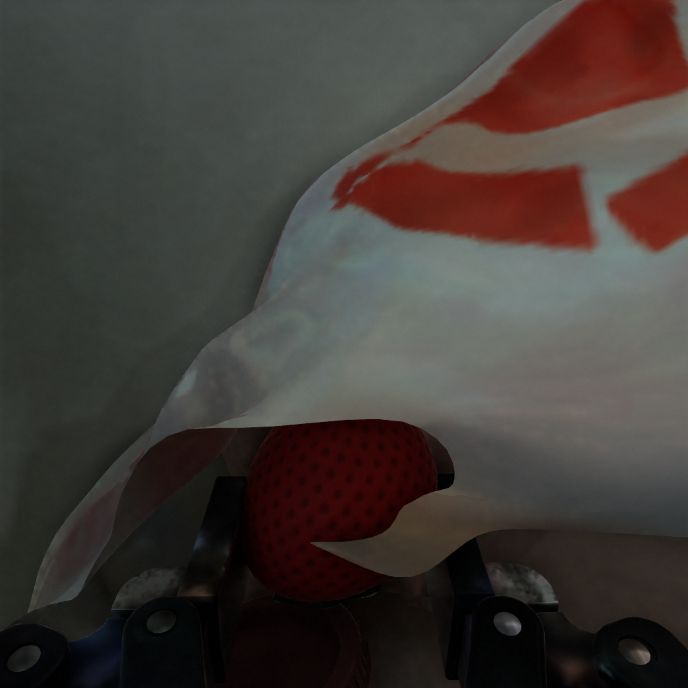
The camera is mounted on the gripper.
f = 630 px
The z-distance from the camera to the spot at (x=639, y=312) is 0.103 meters.
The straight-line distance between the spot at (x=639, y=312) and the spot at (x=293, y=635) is 0.109 meters.
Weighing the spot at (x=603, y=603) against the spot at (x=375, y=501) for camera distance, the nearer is the spot at (x=375, y=501).
